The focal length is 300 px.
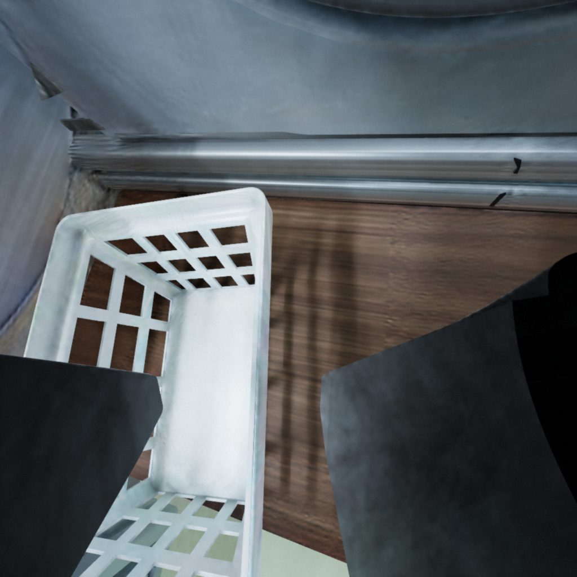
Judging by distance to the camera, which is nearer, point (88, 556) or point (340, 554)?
point (340, 554)

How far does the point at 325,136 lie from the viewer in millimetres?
142

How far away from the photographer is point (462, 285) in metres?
0.147

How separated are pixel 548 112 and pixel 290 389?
155 millimetres

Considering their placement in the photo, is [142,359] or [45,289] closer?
[45,289]

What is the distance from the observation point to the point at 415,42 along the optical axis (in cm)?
9.5

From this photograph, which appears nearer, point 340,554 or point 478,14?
point 478,14

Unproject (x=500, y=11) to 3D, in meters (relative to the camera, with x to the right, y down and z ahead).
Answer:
(0.046, -0.060, 0.065)

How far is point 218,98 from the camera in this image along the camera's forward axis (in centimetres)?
13.2

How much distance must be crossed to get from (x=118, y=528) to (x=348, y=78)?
34.5cm

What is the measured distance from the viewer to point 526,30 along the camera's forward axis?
0.283 feet

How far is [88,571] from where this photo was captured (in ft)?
0.357

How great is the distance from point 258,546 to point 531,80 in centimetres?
16.8

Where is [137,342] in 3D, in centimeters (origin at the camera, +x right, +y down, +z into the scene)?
(-8.0, 2.9, 15.9)

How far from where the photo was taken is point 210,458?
0.153 metres

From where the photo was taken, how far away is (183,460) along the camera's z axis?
6.13 inches

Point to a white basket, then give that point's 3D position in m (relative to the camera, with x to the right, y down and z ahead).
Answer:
[201,363], at (-0.048, 0.042, 0.167)
